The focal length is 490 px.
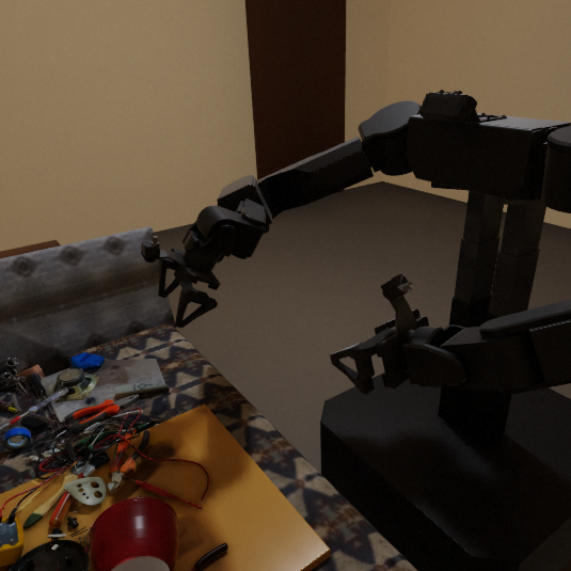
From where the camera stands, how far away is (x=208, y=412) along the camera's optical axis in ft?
3.461

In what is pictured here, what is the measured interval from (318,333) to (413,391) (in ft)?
2.719

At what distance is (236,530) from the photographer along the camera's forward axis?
78.6 centimetres

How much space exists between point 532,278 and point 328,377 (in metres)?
0.996

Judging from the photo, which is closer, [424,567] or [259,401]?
[424,567]

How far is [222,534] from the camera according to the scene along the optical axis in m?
0.782

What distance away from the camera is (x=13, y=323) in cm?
123.4

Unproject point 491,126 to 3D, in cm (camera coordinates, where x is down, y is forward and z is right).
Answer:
(-26.2, 81.1, 34.0)

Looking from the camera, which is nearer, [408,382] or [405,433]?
[405,433]

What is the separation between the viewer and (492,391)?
111.1 centimetres

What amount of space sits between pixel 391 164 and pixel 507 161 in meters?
0.280

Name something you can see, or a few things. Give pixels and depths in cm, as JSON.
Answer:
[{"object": "lantern", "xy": [148, 562], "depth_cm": 63.8}, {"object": "white plastic plate", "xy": [85, 482], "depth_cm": 86.5}]

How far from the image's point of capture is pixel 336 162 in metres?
1.043

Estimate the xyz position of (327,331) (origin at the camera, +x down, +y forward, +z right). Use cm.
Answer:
(20.6, 219.5, 18.6)

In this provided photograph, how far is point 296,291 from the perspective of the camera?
2.573 meters

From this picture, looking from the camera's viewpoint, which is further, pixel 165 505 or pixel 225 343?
pixel 225 343

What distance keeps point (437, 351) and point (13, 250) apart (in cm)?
190.7

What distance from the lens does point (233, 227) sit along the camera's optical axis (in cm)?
84.2
